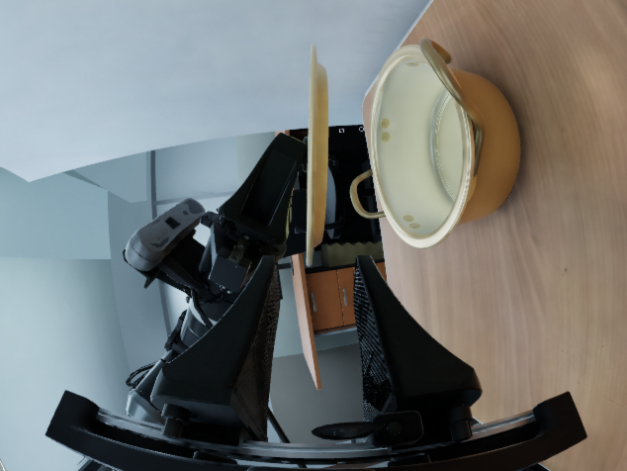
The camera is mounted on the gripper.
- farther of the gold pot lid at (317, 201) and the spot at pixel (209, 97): the spot at pixel (209, 97)
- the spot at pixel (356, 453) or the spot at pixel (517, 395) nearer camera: the spot at pixel (356, 453)
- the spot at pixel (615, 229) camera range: 11.3 cm
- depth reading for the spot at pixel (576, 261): 14.6 cm
